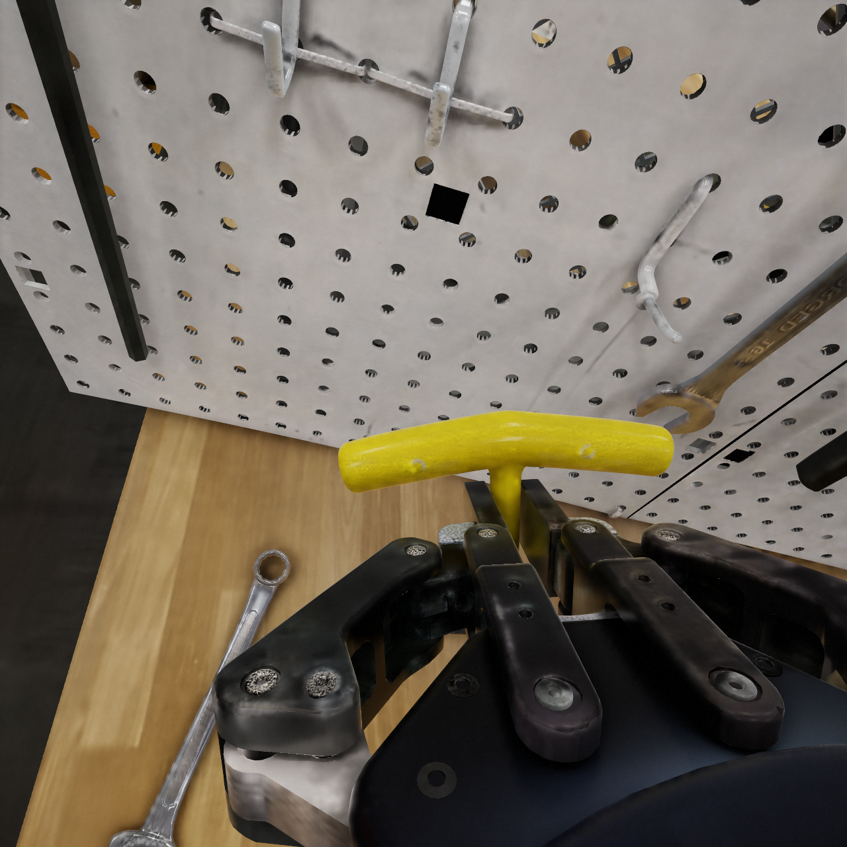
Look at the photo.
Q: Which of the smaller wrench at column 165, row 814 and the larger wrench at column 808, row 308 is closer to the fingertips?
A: the larger wrench
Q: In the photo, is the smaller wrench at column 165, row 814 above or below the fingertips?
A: below
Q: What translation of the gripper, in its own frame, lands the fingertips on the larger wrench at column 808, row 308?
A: right: 11.9 cm / up: 6.5 cm / forward: 2.8 cm
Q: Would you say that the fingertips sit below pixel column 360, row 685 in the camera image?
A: no
